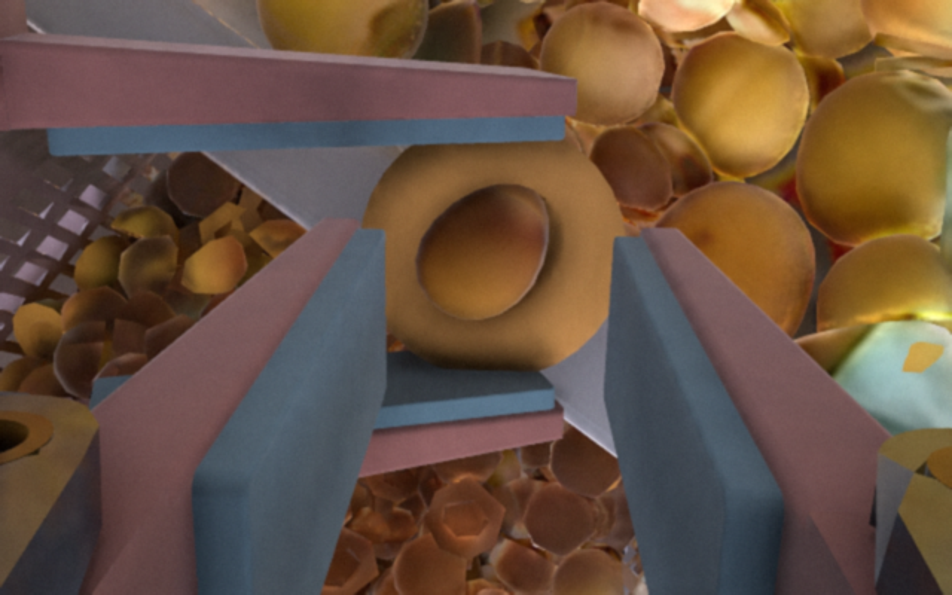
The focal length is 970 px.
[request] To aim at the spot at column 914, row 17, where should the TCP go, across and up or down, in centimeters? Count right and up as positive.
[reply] [7.5, 3.1]
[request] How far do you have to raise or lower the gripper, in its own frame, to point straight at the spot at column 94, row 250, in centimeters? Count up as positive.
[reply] -8.0
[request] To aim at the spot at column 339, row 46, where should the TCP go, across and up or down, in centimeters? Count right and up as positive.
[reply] [-3.5, 2.5]
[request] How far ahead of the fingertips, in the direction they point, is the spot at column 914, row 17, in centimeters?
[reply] 8.4
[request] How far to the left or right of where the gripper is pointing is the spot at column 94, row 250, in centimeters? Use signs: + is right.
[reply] -19.5
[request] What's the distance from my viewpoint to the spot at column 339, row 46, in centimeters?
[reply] 20.4
